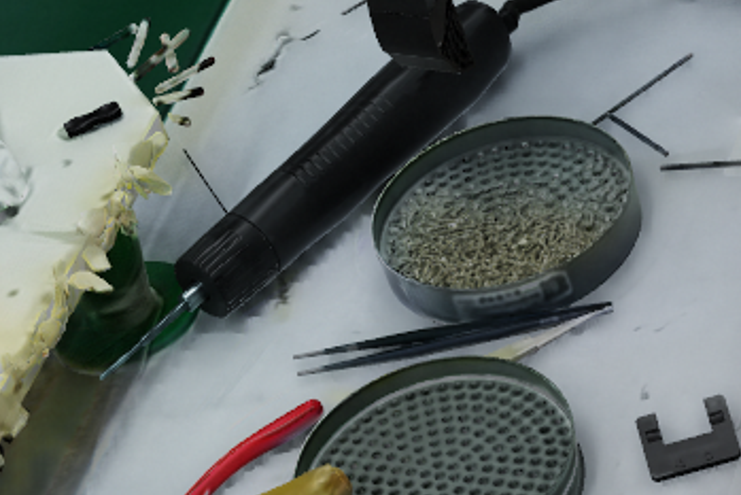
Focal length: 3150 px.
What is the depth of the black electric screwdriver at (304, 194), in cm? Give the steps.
True size ≈ 3.6 cm
Edge pixels: (279, 166), (333, 227)
Apparent size = √((333 - 279)² + (227 - 166)²) = 81 px
Distance = focal length × true size / apparent size = 3150 × 3.6 / 81 = 140.0 cm
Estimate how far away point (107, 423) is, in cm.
135.7
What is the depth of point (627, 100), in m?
1.42
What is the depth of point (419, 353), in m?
1.33
